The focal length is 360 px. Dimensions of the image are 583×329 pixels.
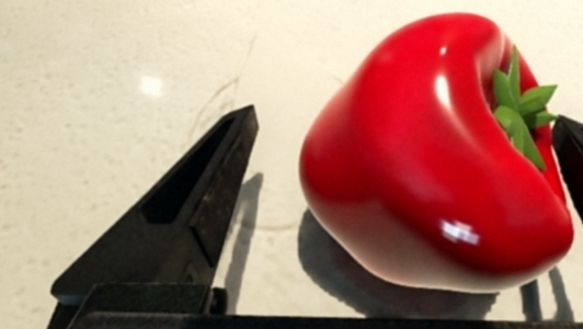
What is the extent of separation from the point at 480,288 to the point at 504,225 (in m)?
0.022

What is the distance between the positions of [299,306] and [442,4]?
16.4 cm

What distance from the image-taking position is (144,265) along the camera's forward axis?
0.249ft

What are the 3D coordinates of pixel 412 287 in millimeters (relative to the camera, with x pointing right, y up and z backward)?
(45, -44, -122)

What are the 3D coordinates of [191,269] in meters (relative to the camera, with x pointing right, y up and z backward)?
(-0.019, -0.023, -0.087)

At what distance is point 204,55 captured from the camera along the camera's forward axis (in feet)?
0.625

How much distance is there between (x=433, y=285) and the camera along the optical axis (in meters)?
0.087

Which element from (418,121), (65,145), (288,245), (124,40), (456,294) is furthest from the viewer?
(124,40)

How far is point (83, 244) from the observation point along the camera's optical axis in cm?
15.7

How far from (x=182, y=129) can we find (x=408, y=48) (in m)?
0.120

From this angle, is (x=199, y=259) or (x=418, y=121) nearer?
(x=418, y=121)

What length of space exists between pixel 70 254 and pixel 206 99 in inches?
3.08

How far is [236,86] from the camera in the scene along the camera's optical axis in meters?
0.178

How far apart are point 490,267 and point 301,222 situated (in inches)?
3.26

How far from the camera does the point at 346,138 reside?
8.0 cm

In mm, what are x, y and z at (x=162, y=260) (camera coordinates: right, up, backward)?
(-22, -18, -76)

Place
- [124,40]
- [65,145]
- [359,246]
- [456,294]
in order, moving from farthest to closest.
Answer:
1. [124,40]
2. [65,145]
3. [456,294]
4. [359,246]

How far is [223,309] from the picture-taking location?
2.51 inches

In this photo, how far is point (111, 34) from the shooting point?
0.681 ft

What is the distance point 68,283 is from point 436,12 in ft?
0.605

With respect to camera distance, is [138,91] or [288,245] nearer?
[288,245]

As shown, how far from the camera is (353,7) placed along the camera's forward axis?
7.44 inches

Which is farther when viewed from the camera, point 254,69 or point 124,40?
point 124,40
